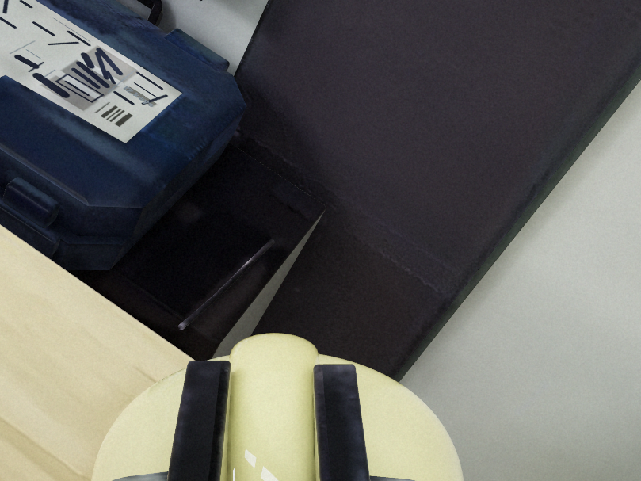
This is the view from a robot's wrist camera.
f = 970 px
<question>Compare the depth of the spot at (489, 263) and the spot at (492, 463). Which is farther?</question>
<answer>the spot at (492, 463)</answer>
<question>Is the spot at (285, 406) nearer to the point the photo was taken from than the spot at (580, 371)?</question>
<answer>yes</answer>
<question>Work out how far the spot at (471, 359) is from the camera's viewpoint.</question>
<answer>105.7 cm</answer>
<question>Work out how far the spot at (257, 130) is from the camera's viewpoint.</question>
<answer>99.1 cm</answer>
<question>What's the depth to the spot at (248, 82)?</question>
<answer>96.5 cm</answer>
<question>Can you estimate how far the spot at (492, 463) is from the spot at (248, 82)?</question>
<answer>51.7 cm</answer>
<question>What is the direct line distance between the spot at (580, 371) and the spot at (471, 359)?</question>
<answer>11.5 cm</answer>
